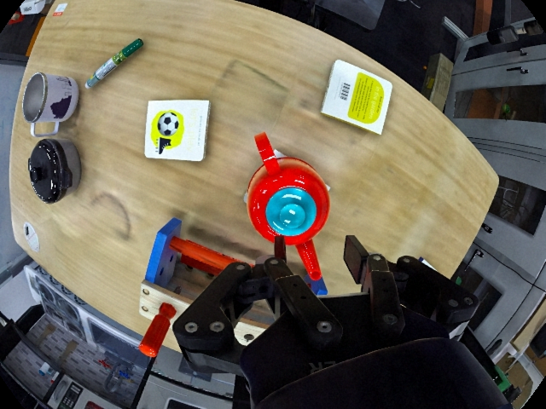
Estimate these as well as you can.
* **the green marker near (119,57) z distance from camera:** 10 inches
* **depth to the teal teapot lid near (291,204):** 9 inches
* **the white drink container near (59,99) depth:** 9 inches
